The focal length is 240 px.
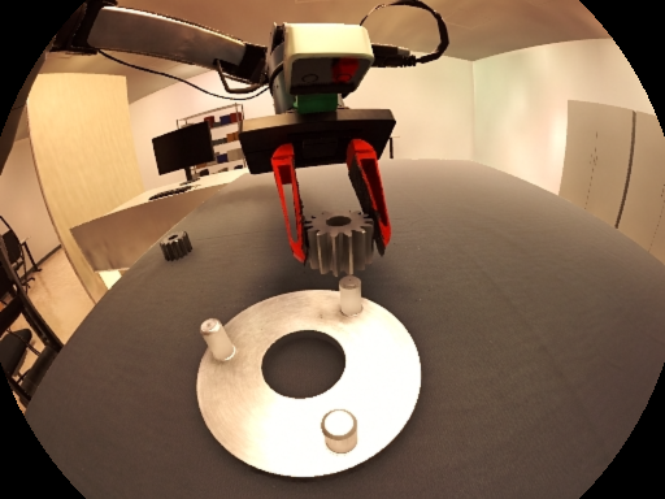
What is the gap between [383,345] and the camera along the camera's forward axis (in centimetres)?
13.7

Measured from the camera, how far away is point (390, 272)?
8.57 inches

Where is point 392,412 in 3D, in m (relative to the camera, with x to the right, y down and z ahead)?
(0.030, 0.080, 0.098)

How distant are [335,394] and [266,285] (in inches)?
5.05

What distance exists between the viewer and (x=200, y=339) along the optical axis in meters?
0.16

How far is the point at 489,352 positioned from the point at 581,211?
513 millimetres

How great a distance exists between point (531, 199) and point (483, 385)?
47.6cm

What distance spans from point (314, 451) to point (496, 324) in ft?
0.49

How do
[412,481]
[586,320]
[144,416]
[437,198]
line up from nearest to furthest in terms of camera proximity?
[412,481] < [144,416] < [586,320] < [437,198]

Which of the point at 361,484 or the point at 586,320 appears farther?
the point at 586,320

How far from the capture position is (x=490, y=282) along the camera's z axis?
186 millimetres

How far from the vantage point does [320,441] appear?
8.8cm

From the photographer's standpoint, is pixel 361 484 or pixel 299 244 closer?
pixel 361 484

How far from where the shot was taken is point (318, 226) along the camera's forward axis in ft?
0.45

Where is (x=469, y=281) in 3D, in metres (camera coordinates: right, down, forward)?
(0.123, 0.029, 0.192)

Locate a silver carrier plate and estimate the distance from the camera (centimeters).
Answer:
(270, 435), 9.0 centimeters

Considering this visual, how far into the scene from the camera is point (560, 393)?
0.08 metres

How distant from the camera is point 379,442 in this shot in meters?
0.09
